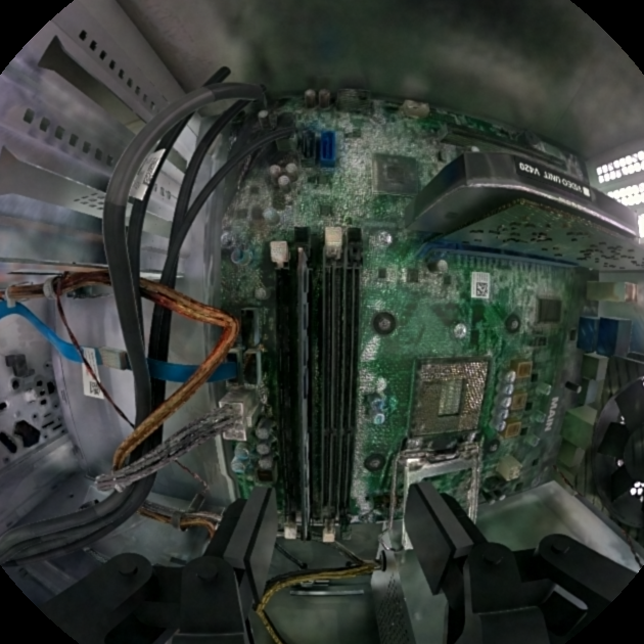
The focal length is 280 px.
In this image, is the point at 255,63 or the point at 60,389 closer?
the point at 255,63

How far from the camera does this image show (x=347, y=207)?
121 millimetres

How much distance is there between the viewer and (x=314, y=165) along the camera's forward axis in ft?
0.379

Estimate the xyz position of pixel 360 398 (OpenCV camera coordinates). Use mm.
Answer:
(19, 37, 131)

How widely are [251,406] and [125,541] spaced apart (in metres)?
0.126

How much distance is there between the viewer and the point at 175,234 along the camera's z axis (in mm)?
87

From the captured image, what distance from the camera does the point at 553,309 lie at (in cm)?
12.3

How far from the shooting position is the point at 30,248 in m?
0.040

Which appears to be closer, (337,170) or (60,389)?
(337,170)

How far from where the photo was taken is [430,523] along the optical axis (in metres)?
0.061

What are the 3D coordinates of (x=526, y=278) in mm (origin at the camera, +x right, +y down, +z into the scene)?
(114, -24, 124)

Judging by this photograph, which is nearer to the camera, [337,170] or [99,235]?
[99,235]

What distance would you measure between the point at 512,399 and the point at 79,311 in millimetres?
270

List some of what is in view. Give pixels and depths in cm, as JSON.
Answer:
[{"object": "orange power wires", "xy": [178, 400], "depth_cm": 8.5}, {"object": "memory module", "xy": [304, 325], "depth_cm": 10.2}]

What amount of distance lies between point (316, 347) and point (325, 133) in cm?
10.1

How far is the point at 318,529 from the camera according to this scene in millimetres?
152

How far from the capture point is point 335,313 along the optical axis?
0.394 ft

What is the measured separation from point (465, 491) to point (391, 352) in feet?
0.367
